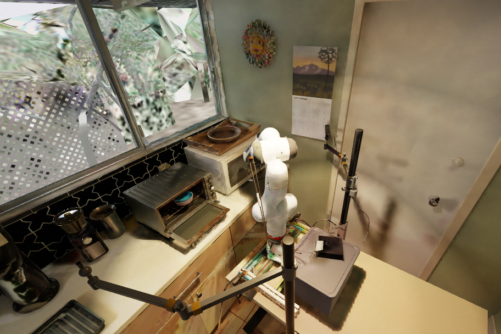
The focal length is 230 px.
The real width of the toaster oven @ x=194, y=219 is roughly 0.50 meters.
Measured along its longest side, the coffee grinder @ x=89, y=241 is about 0.30 meters.
